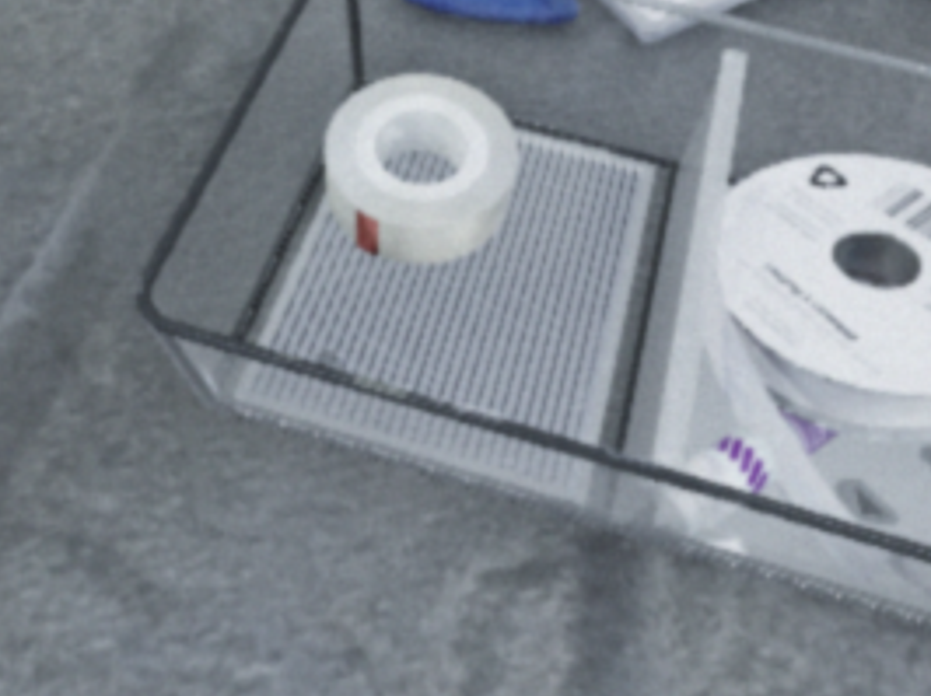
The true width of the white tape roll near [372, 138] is 5.1 centimeters.
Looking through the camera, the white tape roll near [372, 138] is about 25.0 centimeters away.
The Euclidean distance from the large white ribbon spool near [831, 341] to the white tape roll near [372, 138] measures 12.7 centimeters.
